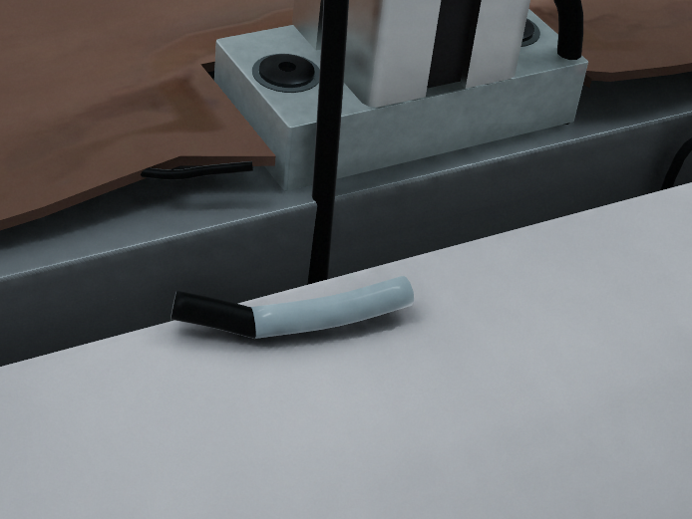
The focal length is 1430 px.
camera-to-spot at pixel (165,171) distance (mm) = 301
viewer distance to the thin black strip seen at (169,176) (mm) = 300
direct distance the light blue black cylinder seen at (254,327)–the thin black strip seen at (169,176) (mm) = 42
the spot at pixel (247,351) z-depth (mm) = 280
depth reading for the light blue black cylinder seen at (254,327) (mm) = 279
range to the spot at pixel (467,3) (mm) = 310
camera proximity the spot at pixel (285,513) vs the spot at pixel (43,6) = spot at pixel (285,513)
